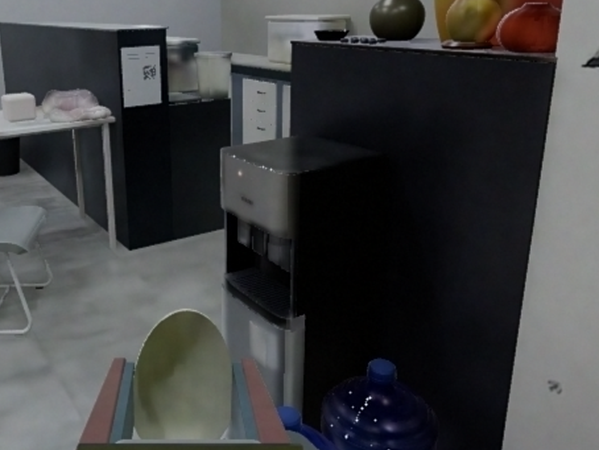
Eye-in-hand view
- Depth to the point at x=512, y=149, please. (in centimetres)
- 133 centimetres
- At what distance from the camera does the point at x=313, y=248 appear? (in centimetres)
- 149 centimetres
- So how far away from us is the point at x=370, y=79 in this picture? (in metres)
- 1.58 metres
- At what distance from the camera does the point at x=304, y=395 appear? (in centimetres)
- 163 centimetres
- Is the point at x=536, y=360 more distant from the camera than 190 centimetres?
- No
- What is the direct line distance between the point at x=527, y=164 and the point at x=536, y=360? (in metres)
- 0.42 metres
